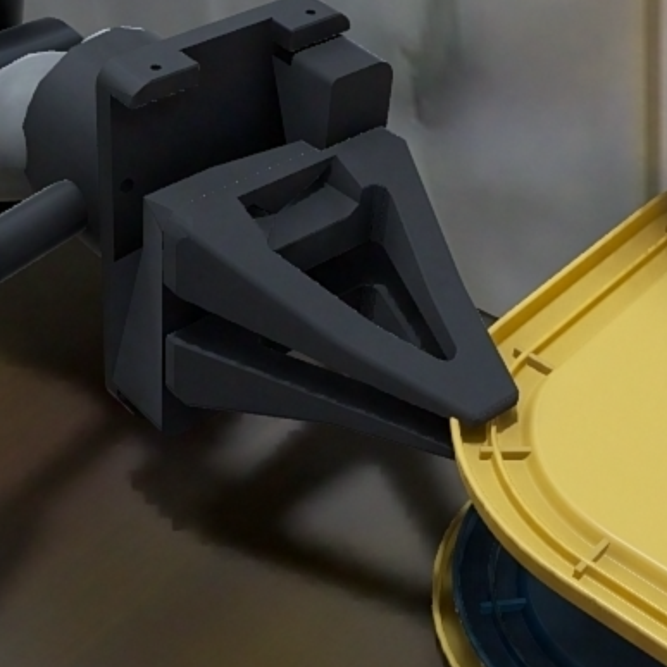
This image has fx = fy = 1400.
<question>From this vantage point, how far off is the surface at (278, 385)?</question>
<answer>31.6 cm</answer>
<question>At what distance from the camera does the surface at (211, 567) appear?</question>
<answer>36.8 cm</answer>
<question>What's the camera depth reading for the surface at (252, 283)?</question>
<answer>30.2 cm</answer>
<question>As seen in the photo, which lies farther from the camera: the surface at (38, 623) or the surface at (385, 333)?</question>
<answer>The surface at (38, 623)</answer>
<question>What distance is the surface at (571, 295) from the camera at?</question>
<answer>34.1 cm</answer>
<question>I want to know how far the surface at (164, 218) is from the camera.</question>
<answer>30.8 cm</answer>
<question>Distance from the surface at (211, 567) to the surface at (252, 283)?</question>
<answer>10.0 cm</answer>
